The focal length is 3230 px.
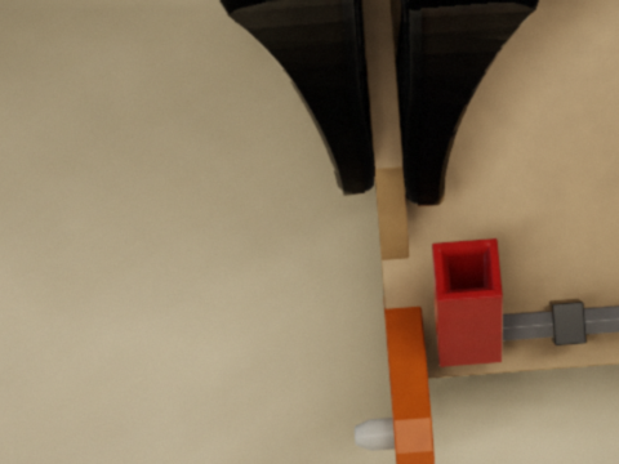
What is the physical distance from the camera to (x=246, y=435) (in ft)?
2.193

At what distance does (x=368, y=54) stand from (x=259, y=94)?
91 millimetres

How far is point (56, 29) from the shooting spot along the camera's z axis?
0.686 meters

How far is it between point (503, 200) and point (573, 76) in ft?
0.089

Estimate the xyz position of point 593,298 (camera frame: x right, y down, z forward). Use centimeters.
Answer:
(5.5, 1.3, 61.9)

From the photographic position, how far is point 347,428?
66.8 cm

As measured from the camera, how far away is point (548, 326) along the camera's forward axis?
610mm

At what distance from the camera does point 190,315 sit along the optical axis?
0.674m

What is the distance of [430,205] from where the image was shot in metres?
0.601

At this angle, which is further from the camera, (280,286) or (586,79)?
(280,286)

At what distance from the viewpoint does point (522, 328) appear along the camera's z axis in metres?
0.610

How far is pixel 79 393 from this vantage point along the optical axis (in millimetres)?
671

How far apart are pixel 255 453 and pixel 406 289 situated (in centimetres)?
6.6

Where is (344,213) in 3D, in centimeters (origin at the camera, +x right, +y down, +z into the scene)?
(0.7, -0.4, 67.7)

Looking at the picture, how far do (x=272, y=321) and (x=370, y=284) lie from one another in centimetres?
2.2

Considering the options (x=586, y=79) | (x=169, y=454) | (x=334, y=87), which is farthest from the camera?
(x=169, y=454)

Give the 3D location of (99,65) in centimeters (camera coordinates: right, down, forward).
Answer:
(-4.4, -3.5, 68.5)

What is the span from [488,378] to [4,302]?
102 millimetres

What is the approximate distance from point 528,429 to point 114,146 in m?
0.106

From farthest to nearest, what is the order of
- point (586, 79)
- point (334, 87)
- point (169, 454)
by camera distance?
point (169, 454), point (586, 79), point (334, 87)

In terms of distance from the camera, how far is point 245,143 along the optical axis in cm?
68.1

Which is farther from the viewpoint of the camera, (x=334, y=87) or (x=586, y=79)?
(x=586, y=79)

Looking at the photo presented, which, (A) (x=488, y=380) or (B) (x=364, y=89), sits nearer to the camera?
(B) (x=364, y=89)
